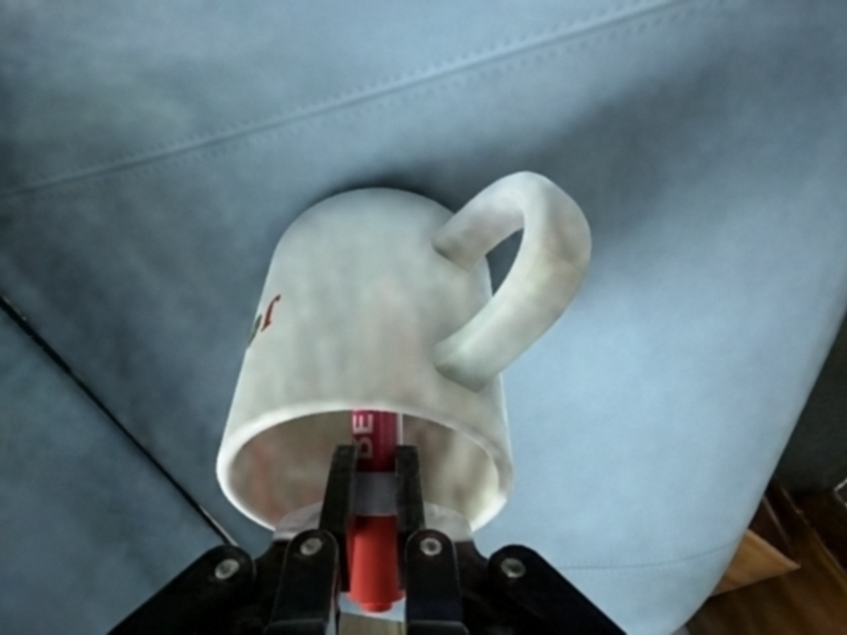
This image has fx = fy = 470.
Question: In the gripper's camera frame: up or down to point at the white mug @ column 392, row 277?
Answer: up

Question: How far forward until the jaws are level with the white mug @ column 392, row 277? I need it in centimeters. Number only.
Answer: 1.0

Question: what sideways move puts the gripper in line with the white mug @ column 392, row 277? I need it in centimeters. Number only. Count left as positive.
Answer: -0.5

